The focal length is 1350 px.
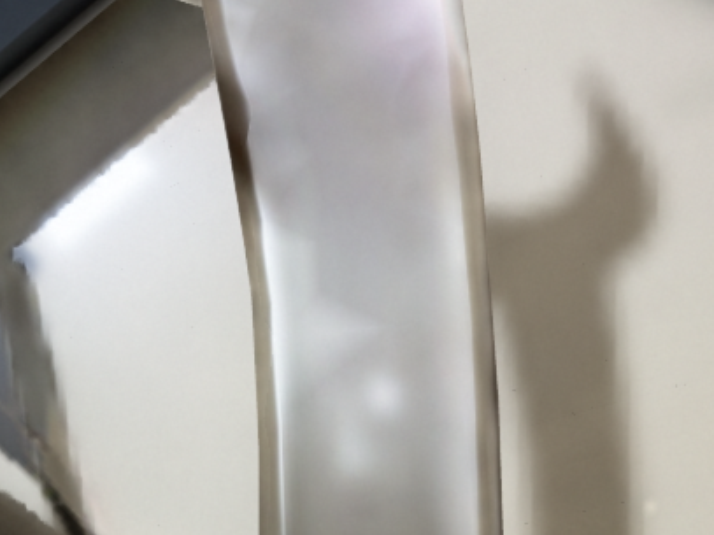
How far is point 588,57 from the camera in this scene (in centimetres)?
19.9

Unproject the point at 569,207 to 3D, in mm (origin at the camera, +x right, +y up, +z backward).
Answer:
(31, 9, -197)

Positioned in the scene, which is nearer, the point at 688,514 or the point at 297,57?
the point at 297,57

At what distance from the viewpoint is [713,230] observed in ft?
0.65

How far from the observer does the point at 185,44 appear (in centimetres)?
20.0

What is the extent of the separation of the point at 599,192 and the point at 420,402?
0.13 meters

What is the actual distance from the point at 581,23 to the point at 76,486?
10.0 centimetres

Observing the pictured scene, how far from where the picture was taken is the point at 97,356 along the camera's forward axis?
0.20 m

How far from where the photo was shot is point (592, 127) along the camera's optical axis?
198 mm

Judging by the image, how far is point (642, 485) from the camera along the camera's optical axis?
194mm

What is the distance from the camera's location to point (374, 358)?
0.253 ft

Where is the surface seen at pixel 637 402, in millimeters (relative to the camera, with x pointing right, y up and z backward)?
(40, -19, -195)

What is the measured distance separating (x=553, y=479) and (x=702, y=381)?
0.084 feet

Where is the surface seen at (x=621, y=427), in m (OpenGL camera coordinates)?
(0.038, -0.023, -0.195)

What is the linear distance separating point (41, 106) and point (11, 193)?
14mm

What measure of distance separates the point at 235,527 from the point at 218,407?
0.02m

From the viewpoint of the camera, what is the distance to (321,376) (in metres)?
0.08

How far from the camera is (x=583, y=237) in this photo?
19.7cm

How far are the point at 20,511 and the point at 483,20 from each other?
9.9cm

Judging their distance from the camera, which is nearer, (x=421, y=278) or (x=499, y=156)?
(x=421, y=278)

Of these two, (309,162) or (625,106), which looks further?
(625,106)
